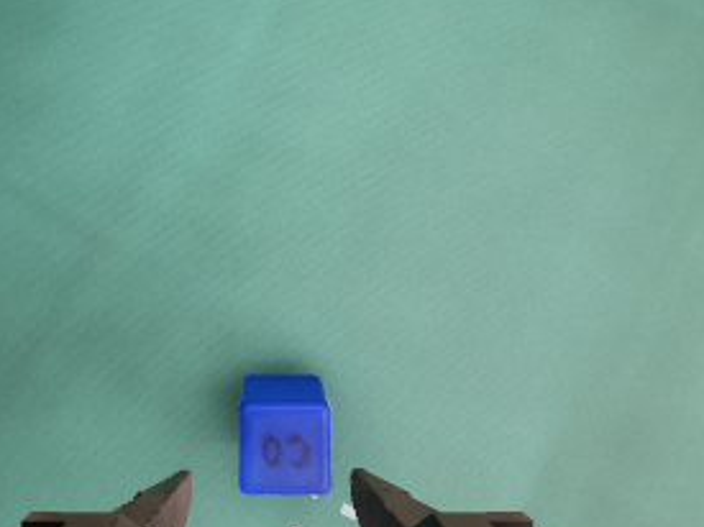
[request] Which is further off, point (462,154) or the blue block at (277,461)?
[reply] Point (462,154), I'd say.
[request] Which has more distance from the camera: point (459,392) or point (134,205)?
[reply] Point (459,392) is further away.
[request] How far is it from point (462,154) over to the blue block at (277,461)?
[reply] Somewhere around 0.175 meters.
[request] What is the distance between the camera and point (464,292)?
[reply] The depth is 0.274 meters.
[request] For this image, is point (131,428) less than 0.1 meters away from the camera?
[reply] No
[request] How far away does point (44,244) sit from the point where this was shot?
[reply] Approximately 0.228 meters.
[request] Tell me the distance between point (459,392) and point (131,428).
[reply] approx 0.170 meters
